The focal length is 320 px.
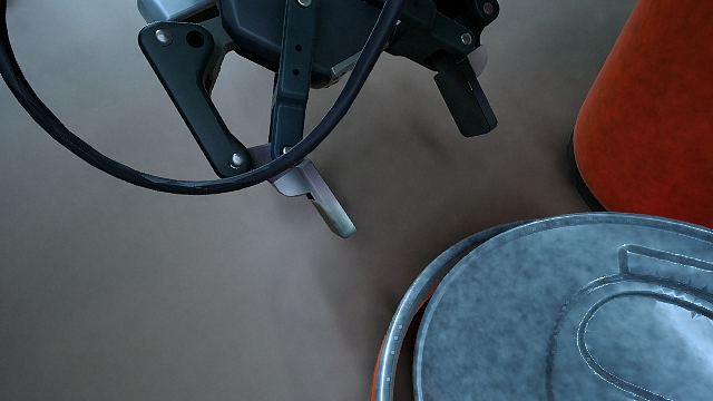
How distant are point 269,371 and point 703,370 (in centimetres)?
18.0

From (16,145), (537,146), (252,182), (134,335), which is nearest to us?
(252,182)

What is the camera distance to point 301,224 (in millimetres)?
233

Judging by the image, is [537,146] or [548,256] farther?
[537,146]

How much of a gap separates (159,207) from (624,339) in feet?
0.994

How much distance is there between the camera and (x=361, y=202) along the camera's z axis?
0.237 meters

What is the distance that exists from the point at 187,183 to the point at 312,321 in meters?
0.119

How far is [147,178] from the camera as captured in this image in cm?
10.4

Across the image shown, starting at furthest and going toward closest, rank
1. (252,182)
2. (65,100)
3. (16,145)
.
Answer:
(65,100)
(16,145)
(252,182)

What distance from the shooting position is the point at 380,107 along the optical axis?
0.990ft

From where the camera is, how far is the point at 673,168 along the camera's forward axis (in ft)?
0.484

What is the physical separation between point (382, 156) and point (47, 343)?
0.264 meters

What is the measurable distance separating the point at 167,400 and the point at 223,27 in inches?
7.58

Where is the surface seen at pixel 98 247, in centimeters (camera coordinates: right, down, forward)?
(-20.3, 3.7, 24.8)

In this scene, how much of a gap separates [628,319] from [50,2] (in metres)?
1.051

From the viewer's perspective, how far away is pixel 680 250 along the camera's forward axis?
0.106 m

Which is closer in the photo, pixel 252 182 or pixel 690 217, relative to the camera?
pixel 252 182

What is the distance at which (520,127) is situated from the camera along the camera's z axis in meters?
0.260

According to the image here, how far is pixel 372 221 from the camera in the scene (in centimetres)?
22.6

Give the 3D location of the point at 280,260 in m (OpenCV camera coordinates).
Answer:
(-0.053, 0.041, 0.218)

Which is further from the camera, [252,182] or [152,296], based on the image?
[152,296]

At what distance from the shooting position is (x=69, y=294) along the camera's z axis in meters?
0.226

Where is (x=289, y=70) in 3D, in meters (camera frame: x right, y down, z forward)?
(-0.025, -0.048, 0.118)
